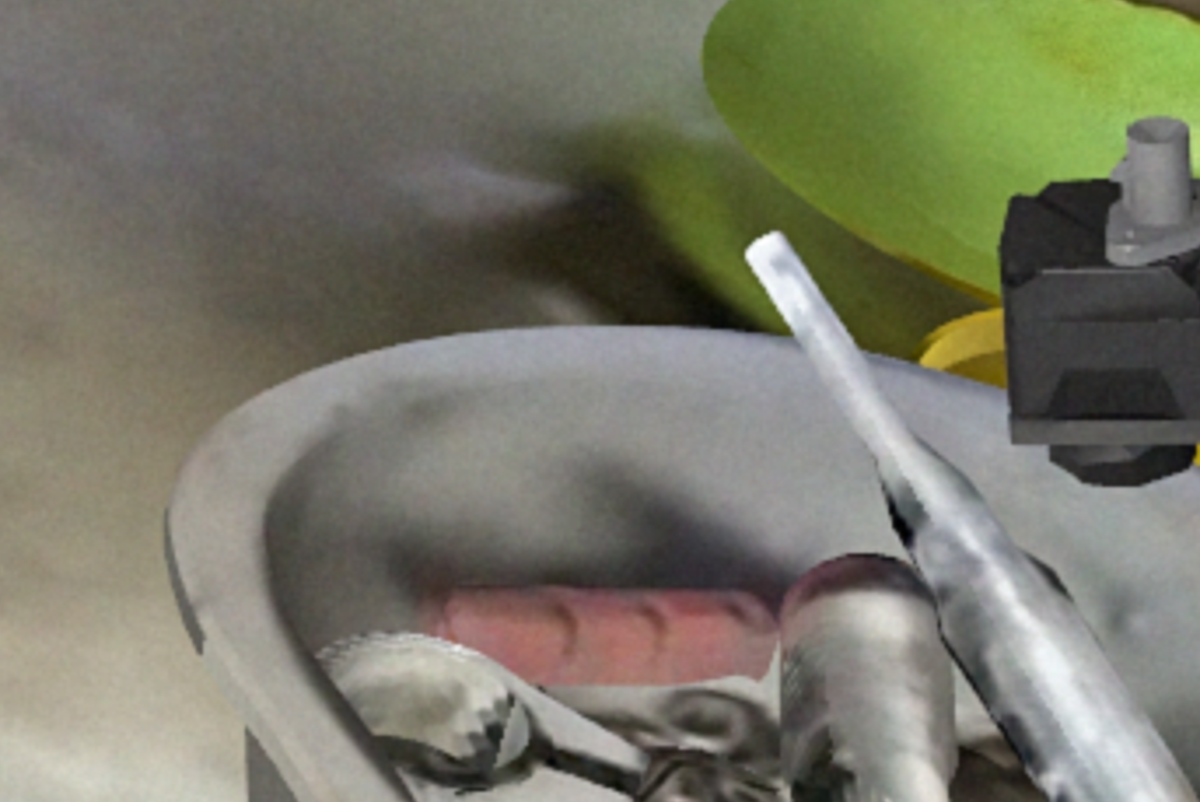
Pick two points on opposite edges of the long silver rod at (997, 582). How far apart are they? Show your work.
Real size ≈ 1.6 cm
Endpoints: (938, 620), (1037, 557)
Apparent size = sqrt((1037 - 938)^2 + (620 - 557)^2) = 117 px
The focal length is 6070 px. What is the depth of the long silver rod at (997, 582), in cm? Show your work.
Distance from the camera = focal length * real size / apparent size = 6070 * 1.6 / 117 = 83.0 cm
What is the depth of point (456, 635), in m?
0.856
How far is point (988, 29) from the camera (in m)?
1.156
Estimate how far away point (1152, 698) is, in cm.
87.3
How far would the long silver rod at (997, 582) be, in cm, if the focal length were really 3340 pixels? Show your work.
Distance from the camera = focal length * real size / apparent size = 3340 * 1.6 / 117 = 45.7 cm
